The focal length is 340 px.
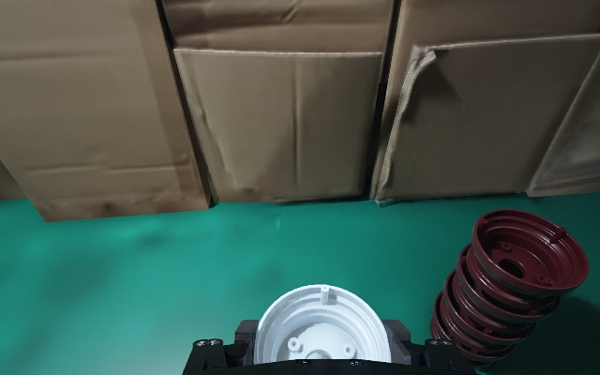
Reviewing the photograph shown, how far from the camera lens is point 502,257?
0.219 m

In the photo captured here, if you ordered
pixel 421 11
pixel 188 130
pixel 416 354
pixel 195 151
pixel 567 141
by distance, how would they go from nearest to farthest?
1. pixel 416 354
2. pixel 421 11
3. pixel 188 130
4. pixel 195 151
5. pixel 567 141

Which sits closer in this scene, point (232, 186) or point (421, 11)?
point (421, 11)

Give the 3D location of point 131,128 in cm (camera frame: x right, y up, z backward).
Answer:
(-15.4, 5.4, -30.9)

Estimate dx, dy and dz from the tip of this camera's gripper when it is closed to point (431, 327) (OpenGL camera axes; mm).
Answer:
(98, -44, -120)

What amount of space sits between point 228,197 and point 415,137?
0.213 m

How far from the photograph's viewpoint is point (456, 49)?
0.910 ft

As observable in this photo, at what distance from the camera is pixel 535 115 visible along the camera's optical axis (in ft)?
1.083

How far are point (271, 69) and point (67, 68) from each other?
163 mm

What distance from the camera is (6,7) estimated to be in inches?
9.38

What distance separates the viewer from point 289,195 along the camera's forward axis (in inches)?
15.12

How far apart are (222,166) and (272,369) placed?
275 mm

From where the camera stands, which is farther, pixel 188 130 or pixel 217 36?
pixel 188 130

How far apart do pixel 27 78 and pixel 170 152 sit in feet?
0.398

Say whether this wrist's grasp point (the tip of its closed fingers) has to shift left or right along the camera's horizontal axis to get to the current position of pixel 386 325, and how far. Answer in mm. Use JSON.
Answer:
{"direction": "right", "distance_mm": 29}

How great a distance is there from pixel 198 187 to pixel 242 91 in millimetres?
124

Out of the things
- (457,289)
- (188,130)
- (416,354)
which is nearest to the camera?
(416,354)

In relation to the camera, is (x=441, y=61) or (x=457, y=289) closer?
(x=457, y=289)

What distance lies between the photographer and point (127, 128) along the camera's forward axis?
1.012 ft

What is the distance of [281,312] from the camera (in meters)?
0.164

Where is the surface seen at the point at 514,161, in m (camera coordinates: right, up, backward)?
(0.233, 0.028, -0.367)

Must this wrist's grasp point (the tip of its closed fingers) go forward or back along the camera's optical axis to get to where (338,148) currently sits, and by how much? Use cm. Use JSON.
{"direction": "forward", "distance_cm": 18.1}

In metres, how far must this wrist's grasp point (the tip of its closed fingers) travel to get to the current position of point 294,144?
0.211

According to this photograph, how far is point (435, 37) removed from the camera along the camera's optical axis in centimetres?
28.2

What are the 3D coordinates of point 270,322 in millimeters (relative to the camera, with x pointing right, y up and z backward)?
(-14, -64, -160)

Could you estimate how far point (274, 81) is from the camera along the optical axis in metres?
0.285

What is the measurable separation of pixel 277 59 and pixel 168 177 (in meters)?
0.169
